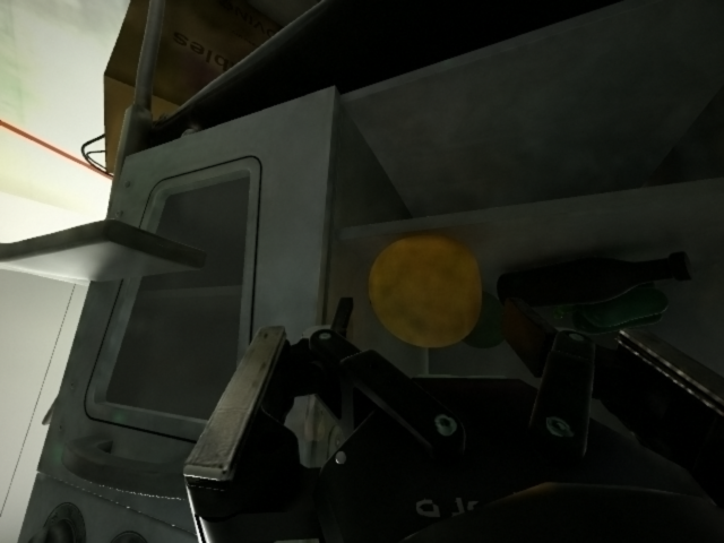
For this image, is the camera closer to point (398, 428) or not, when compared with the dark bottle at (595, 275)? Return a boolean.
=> True
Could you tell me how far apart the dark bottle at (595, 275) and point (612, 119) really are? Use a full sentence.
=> The distance from the dark bottle at (595, 275) to point (612, 119) is 13.0 cm.
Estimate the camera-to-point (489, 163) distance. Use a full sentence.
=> Seen from the camera, point (489, 163) lies at a depth of 28.6 cm.
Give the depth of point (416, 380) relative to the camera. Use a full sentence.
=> From the lens, point (416, 380) is about 9.4 cm away.
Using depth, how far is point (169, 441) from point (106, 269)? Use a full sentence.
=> Between point (169, 441) and point (106, 269), the distance is 11.9 cm.
